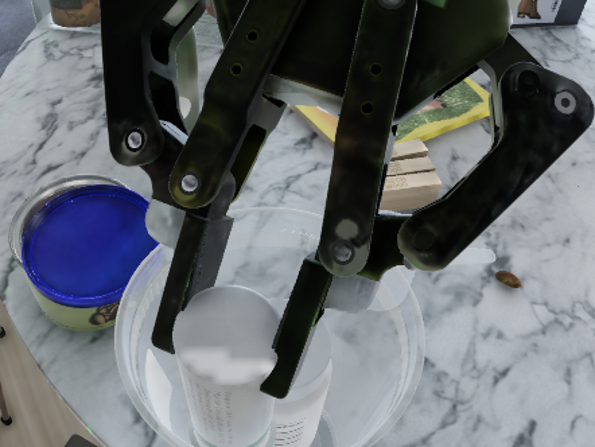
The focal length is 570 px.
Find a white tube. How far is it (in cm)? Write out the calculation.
Location: (222, 368)
Endpoints: (179, 366), (270, 373)
Size in the image = √((270 − 179)² + (373 − 366)²) = 91 px
True size ≈ 2.3 cm
Distance from the camera = focal length × true size / size in the image = 570 × 2.3 / 91 = 14.4 cm
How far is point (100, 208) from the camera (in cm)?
33.3
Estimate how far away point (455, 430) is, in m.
0.335
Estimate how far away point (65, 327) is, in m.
0.349
